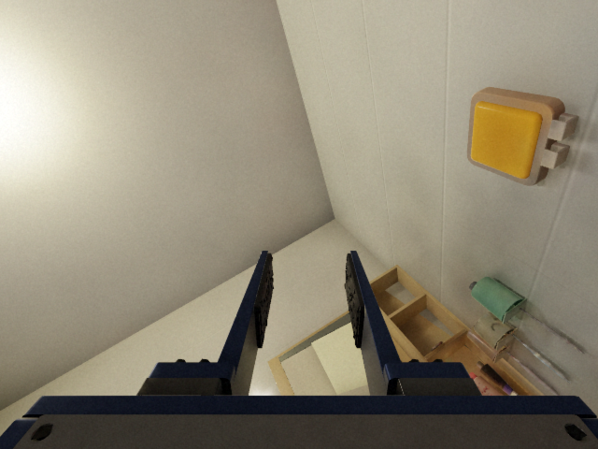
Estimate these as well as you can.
Comparing the dark tube at (503,385) with pixel (329,405), the object at greater depth is the dark tube at (503,385).
Comparing pixel (234,125) with the green container at (493,295), the object at greater depth is pixel (234,125).
Comparing pixel (426,271) with pixel (117,267), the object at greater depth is pixel (117,267).
Comparing pixel (285,394) with pixel (230,443), the object at greater depth is pixel (285,394).
Measured from the camera, pixel (137,258) is 1.6 m away.
